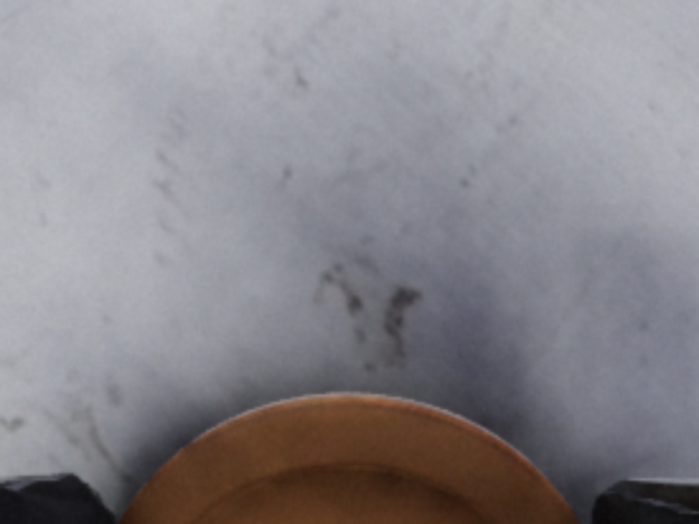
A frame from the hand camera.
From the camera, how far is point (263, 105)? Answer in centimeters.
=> approximately 13.4 centimeters
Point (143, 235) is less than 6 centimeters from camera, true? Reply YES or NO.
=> NO
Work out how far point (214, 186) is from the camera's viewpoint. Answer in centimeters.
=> approximately 13.4 centimeters
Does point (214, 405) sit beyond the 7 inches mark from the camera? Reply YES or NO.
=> NO
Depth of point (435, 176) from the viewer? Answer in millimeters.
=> approximately 133 millimeters
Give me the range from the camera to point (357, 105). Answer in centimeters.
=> approximately 13.4 centimeters
